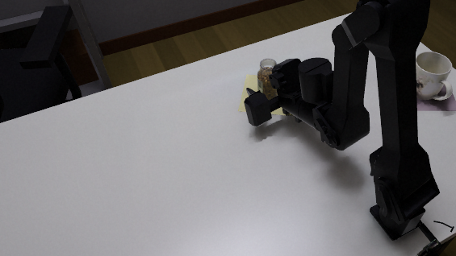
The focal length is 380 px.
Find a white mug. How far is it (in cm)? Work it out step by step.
Position in the image: (430, 68)
Edge pixels: (433, 51), (434, 98)
Size in the image = sqrt((434 - 433)**2 + (98 - 51)**2) = 47 px
Real size ~ 10.4 cm
Depth = focal length * real size / size in the image = 380 * 10.4 / 47 = 84.1 cm
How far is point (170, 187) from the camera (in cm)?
69.5
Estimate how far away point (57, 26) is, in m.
1.08
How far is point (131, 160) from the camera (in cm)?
73.3
